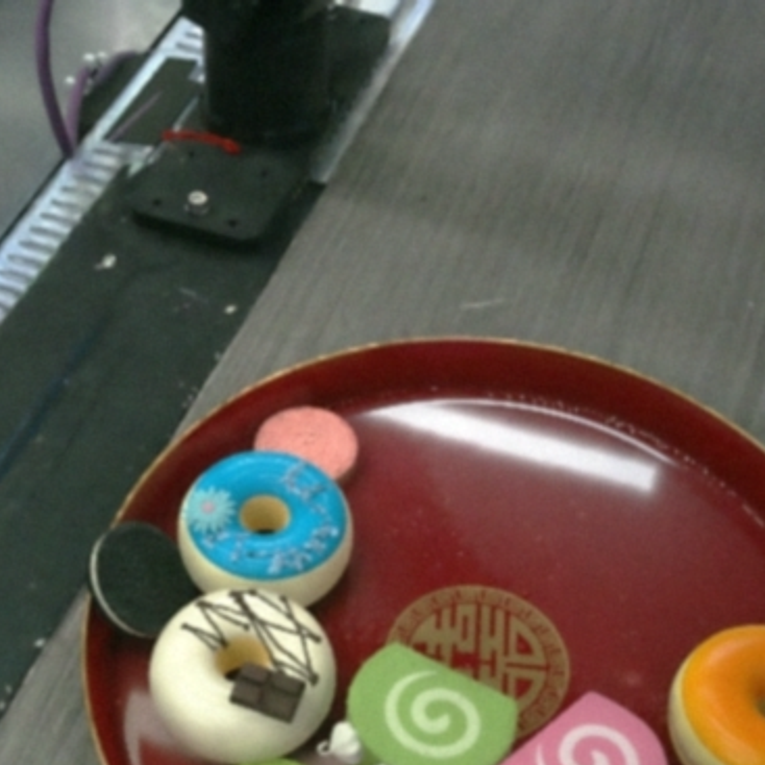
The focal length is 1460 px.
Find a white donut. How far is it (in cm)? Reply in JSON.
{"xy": [265, 632], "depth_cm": 53.9}
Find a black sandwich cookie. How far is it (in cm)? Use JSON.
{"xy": [146, 593], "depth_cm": 55.9}
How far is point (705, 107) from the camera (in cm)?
78.2
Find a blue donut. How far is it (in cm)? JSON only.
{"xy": [288, 555], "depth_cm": 55.5}
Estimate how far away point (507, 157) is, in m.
0.758
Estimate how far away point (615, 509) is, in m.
0.610
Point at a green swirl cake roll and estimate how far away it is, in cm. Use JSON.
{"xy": [413, 732], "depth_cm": 50.6}
